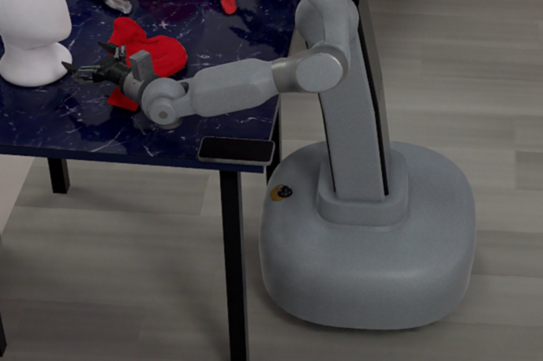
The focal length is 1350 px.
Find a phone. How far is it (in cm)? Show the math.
Pixel: (227, 147)
Endpoints: (199, 148), (273, 153)
Span in the image = sqrt((273 - 199)^2 + (153 - 148)^2) = 74 px
Actual span: about 15.8 cm
Distance = focal length * actual span / span in the image = 1350 * 15.8 / 74 = 288.2 cm
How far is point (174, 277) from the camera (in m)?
3.660
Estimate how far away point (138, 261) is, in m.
3.707
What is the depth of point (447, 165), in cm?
364.7
